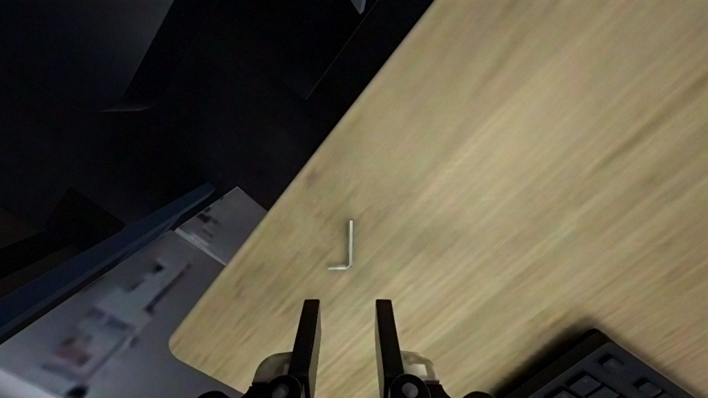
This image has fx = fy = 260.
### I'm trying to figure out how much farther back the point at (205, 340) is than the hex key at (352, 239). Any idea?
The gap is 3.2 cm.

### Need depth of the point at (664, 100) from the camera.
13.9 cm from the camera.

### How far from the camera would you say the point at (505, 108) is?
Roughly 14.0 cm from the viewpoint.

### What's the length of the vector from the hex key at (352, 239) to the point at (612, 362)?
Just about 18.6 cm.

